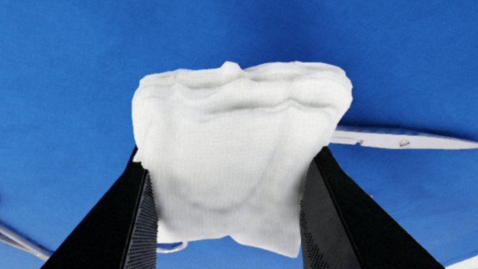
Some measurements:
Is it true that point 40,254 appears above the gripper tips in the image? No.
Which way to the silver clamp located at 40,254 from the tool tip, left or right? For the silver clamp located at 40,254, it's left.
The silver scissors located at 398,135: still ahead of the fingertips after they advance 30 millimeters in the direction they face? yes
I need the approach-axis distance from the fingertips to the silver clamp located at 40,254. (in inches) 4.5 inches or so.
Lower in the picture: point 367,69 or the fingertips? In the picture, the fingertips appear lower than point 367,69.
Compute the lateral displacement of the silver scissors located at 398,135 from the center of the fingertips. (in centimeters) 8.5 centimeters right.
